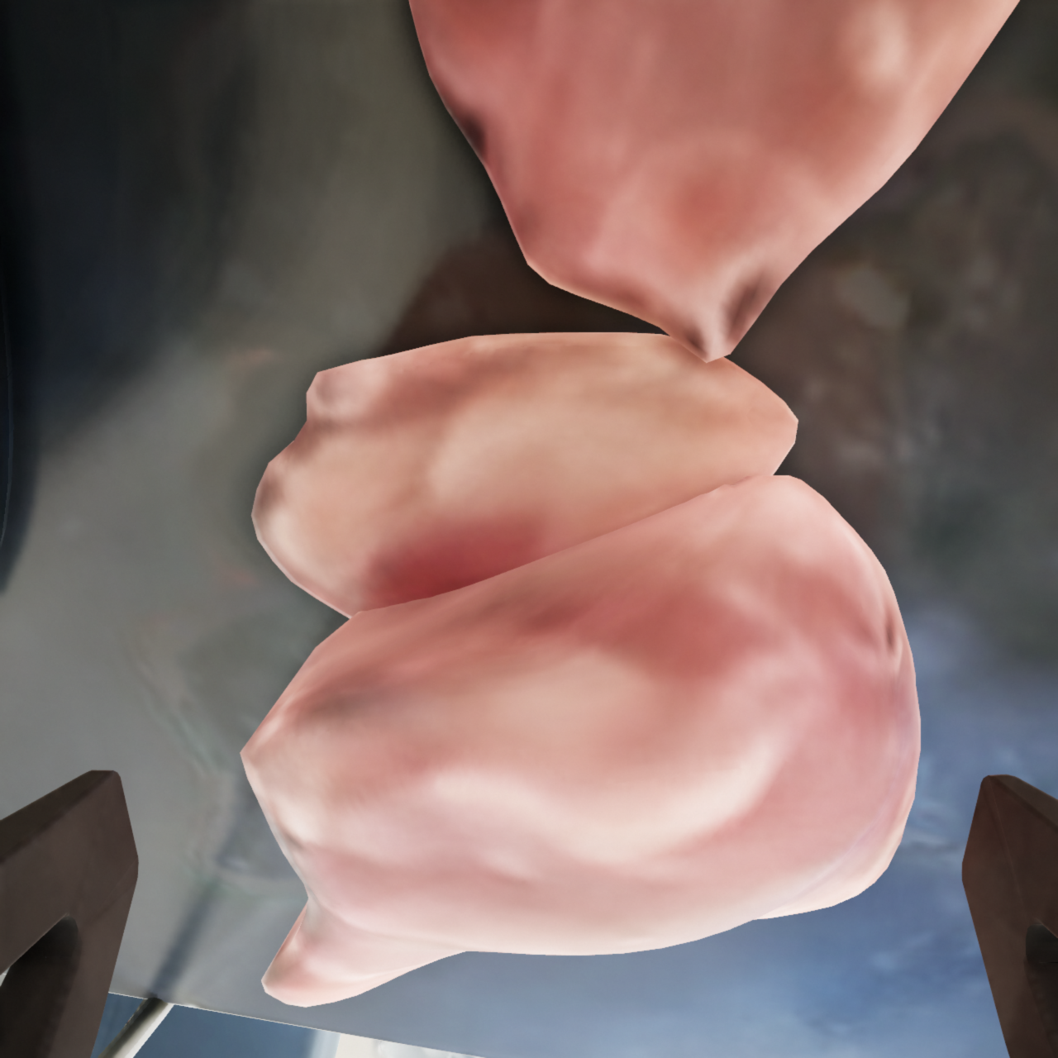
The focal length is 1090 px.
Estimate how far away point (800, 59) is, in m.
0.082
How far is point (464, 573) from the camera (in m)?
0.114
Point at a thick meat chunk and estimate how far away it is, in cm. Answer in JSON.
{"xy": [627, 685], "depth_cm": 8.4}
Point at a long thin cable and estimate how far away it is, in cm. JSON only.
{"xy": [128, 1040], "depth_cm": 21.4}
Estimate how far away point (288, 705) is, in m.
0.102
